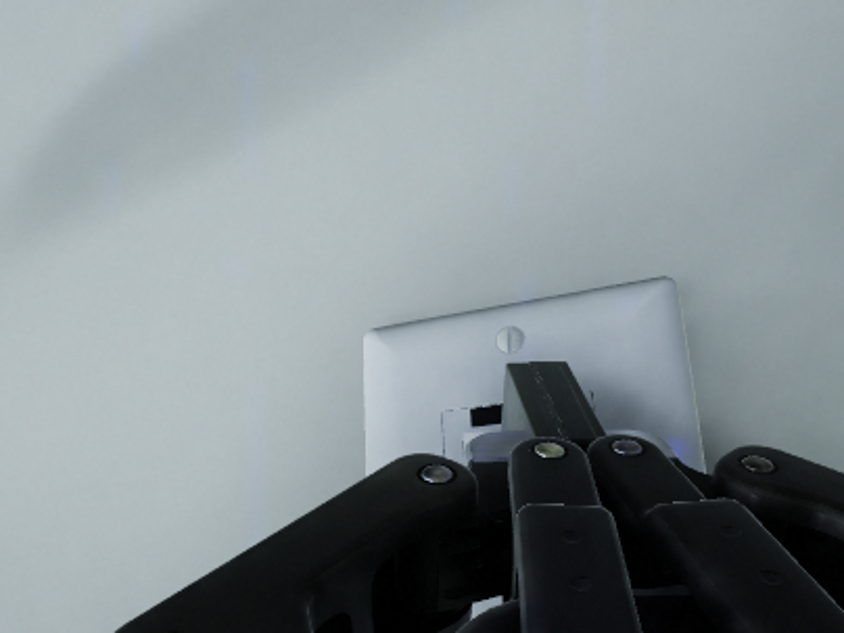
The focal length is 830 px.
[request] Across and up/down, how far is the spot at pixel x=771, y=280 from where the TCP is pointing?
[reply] 5.4 cm right / 2.1 cm up
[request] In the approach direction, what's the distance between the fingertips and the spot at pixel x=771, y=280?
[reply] 1.6 cm
